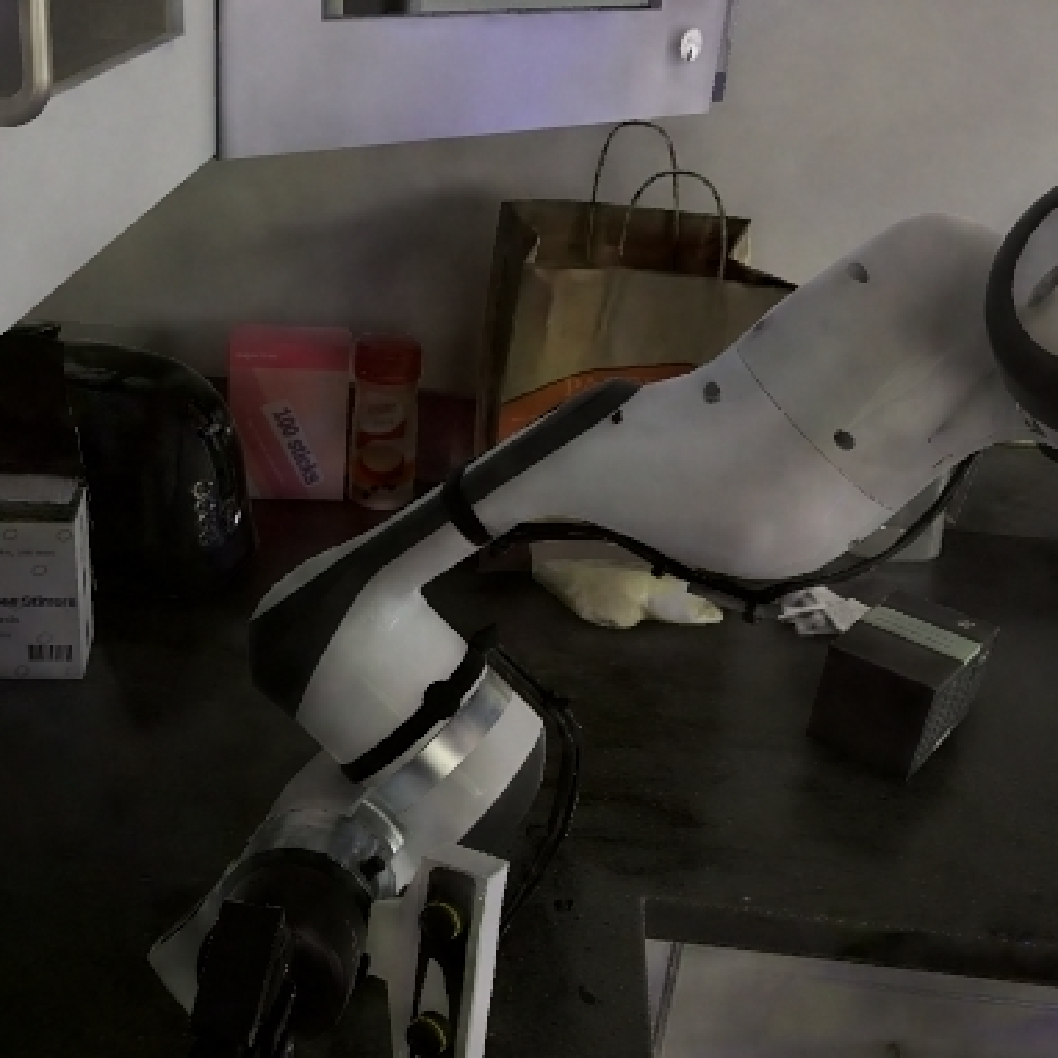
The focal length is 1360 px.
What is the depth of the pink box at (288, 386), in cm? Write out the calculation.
True span ≈ 17.6 cm
Edge pixels: (288, 326), (288, 497)
Span in pixels = 497 - 326 = 171 px
Distance from the camera = focal length × true span / span in pixels = 1360 × 17.6 / 171 = 140.0 cm
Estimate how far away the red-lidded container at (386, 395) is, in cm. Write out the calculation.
True span ≈ 17.9 cm
Edge pixels: (383, 509), (388, 332)
Span in pixels = √((388 - 383)² + (509 - 332)²) = 177 px
Distance from the camera = focal length × true span / span in pixels = 1360 × 17.9 / 177 = 137.5 cm
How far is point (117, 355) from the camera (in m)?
1.239
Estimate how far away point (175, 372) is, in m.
1.227
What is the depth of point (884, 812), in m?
1.007
